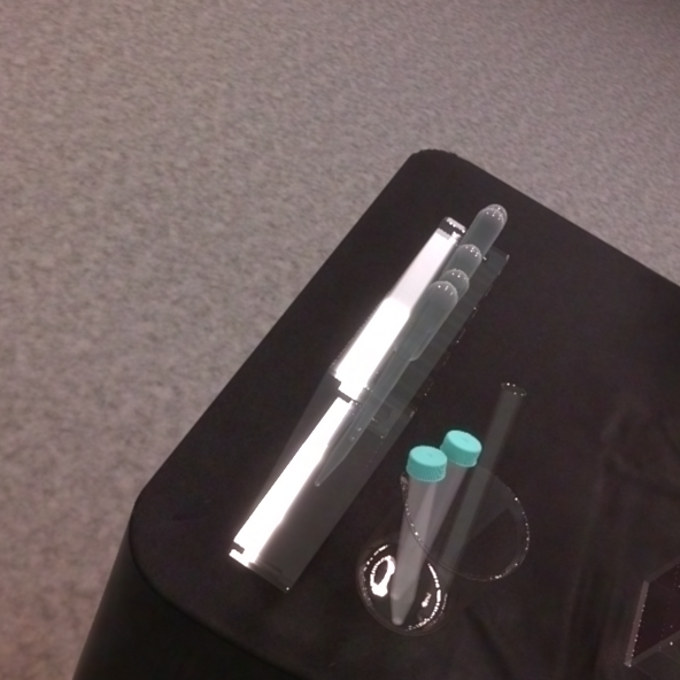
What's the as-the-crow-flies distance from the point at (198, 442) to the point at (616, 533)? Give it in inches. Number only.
12.7
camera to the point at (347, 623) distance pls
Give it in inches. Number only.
19.8
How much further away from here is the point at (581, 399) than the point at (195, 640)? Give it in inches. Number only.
8.9
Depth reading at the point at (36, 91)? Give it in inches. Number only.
74.4
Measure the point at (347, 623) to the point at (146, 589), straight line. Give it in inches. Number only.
4.8
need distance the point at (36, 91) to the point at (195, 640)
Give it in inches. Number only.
66.9
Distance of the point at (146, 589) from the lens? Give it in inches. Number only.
19.0
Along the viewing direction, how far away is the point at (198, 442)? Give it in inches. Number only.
21.7
